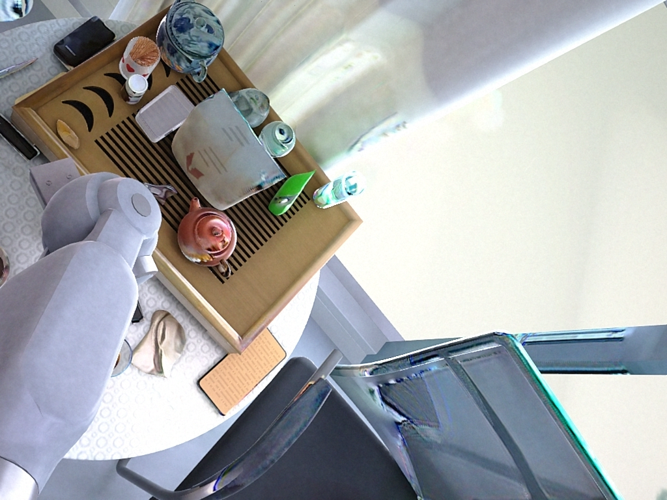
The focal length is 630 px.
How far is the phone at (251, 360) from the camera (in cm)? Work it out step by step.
Actual span ≈ 14.9 cm
Edge pixels: (208, 400), (276, 339)
Apparent span = √((276 - 208)² + (400 - 339)²) = 91 px
Depth = focal length · actual span / apparent span = 630 · 14.9 / 91 = 103.2 cm
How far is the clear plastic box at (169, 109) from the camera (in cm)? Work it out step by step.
Actual span ≈ 8.2 cm
Edge pixels: (143, 130), (186, 97)
Apparent span = √((186 - 143)² + (130 - 97)²) = 54 px
Depth = focal length · actual span / apparent span = 630 · 8.2 / 54 = 95.7 cm
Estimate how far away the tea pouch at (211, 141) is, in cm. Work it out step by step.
Actual span ≈ 14.1 cm
Edge pixels: (190, 111), (250, 195)
Apparent span = √((250 - 190)² + (195 - 111)²) = 103 px
Depth = focal length · actual span / apparent span = 630 · 14.1 / 103 = 86.2 cm
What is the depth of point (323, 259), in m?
1.053
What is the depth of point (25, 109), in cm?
85.4
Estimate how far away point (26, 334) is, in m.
0.392
